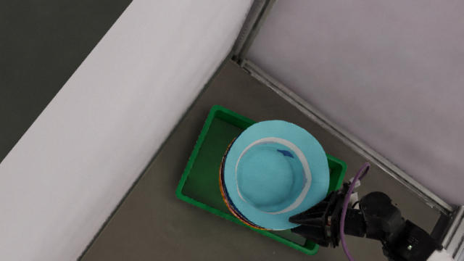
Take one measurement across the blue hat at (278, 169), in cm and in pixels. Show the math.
True span: about 23.6 cm
Endpoints: (240, 212), (311, 134)
Span in the image = sqrt((311 - 240)^2 + (212 - 134)^2) = 105 px
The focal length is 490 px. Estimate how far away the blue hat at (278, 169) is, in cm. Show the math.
Distance from the camera = focal length * true span / span in the image = 490 * 23.6 / 105 = 110.1 cm
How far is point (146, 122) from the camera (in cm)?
76.6
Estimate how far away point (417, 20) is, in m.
0.816
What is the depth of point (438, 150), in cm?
115.9
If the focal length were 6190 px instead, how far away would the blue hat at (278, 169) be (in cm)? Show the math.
Distance from the camera = focal length * true span / span in the image = 6190 * 23.6 / 105 = 1391.3 cm
